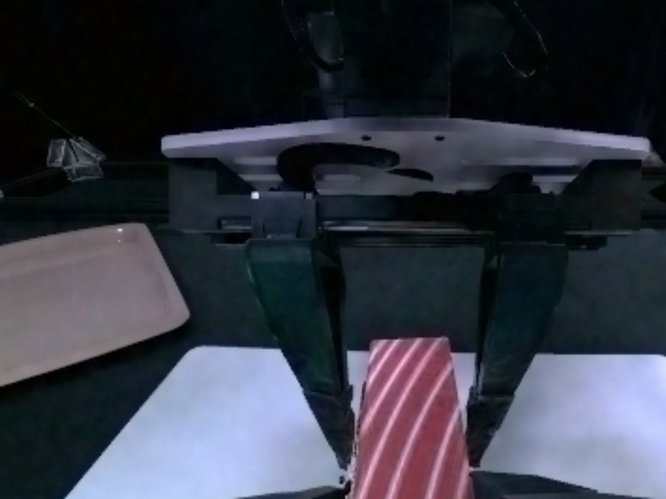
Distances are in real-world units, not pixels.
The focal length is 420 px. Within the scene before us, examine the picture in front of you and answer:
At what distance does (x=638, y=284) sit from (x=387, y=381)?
0.915 ft

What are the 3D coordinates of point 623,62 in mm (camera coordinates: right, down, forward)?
(373, -222, 511)

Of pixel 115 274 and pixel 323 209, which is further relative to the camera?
pixel 115 274

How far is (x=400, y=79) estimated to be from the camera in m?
0.12

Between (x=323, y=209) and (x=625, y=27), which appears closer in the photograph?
(x=323, y=209)

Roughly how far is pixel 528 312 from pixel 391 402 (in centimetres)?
5.2

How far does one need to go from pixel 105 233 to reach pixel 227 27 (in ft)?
1.03

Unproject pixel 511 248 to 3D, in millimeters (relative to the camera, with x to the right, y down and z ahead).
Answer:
(55, 1, 117)

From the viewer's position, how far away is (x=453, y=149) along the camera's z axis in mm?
128

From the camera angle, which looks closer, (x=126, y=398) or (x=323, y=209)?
(x=323, y=209)

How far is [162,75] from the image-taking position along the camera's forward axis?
0.66 m

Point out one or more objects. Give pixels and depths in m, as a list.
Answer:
- rectangular tray (32, 316): 0.332 m

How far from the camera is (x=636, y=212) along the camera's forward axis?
11.7cm

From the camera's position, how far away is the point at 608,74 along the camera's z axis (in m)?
0.52

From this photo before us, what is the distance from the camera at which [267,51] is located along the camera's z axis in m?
0.63

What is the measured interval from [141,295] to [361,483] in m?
0.30

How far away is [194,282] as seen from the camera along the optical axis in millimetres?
363

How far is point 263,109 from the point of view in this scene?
2.194 feet
